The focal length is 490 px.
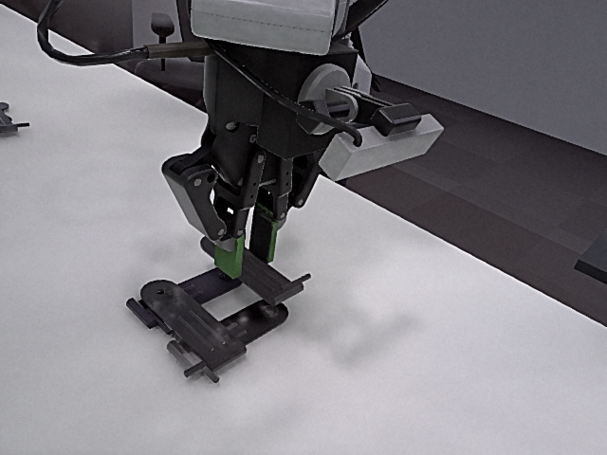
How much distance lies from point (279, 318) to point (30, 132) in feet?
1.43

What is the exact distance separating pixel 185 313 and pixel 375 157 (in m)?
0.20

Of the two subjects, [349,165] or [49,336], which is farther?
[49,336]

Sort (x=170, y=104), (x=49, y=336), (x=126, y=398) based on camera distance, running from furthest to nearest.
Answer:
(x=170, y=104) > (x=49, y=336) > (x=126, y=398)

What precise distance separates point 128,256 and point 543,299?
38.4 cm

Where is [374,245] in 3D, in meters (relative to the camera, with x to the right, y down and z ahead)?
(0.072, 0.018, 0.506)

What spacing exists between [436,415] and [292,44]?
25.5 cm

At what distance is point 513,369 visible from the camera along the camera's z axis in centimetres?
38.2

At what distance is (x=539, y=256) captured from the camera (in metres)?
2.00

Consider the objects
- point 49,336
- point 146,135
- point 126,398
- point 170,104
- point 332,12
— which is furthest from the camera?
point 170,104

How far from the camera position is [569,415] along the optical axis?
350 mm

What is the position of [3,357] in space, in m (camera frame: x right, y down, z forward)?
(-0.195, 0.085, 0.321)

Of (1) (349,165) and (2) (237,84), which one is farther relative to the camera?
(2) (237,84)

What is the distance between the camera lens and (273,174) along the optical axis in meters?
0.35

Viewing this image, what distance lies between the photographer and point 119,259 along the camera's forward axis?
0.43 m

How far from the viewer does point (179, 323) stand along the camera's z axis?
35.4cm

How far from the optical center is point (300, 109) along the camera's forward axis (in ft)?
0.77

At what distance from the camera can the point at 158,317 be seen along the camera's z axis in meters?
0.36

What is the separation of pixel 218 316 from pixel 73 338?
102mm

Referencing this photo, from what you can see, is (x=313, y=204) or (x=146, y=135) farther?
(x=146, y=135)

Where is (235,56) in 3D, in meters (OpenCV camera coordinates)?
(-0.038, -0.095, 0.275)

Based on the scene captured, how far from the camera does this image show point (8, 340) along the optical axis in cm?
33.3
